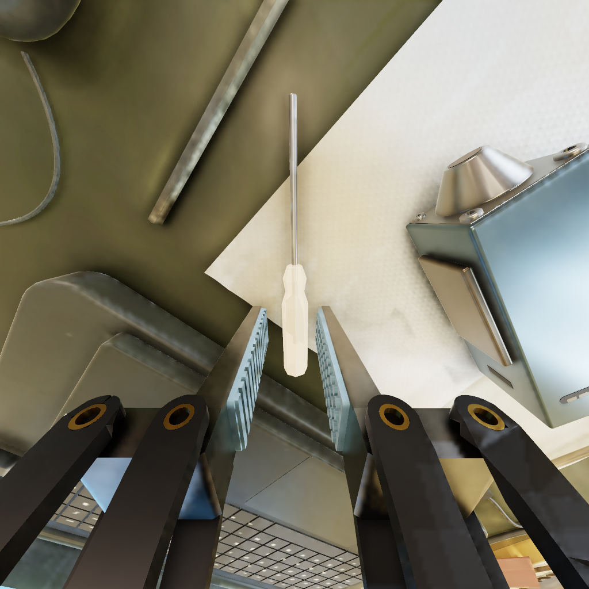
range the thin rod seen at (262, 26) to pixel (536, 243) (m): 0.129
farther item, the thin screwdriver seen at (295, 365) vs pixel (536, 243): thin screwdriver seen at (295, 365)
lens-to-thin rod seen at (262, 26) distance (m): 0.074
